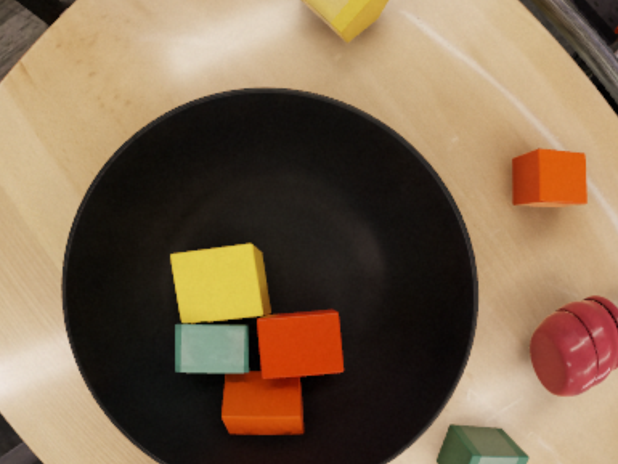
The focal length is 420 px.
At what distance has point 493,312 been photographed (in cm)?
22.0

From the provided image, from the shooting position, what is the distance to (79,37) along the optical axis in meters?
0.215

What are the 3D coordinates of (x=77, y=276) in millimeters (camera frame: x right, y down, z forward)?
(-99, 21, 160)

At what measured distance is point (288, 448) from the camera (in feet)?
0.598

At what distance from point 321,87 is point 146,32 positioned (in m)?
0.112

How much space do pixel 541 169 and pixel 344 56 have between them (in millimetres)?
123

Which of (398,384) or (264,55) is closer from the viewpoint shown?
(398,384)

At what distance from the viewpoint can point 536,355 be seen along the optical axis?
20.4cm

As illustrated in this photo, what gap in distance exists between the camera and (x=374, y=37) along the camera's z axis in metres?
0.217

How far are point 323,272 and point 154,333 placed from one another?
9.3 centimetres

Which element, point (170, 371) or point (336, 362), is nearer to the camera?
point (336, 362)

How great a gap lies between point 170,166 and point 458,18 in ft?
0.612

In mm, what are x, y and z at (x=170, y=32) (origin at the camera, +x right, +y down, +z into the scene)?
(-81, -117, 216)

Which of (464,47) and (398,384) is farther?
(464,47)

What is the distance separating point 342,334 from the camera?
0.215 m

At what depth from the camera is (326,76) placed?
217 mm

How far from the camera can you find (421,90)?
0.715 ft
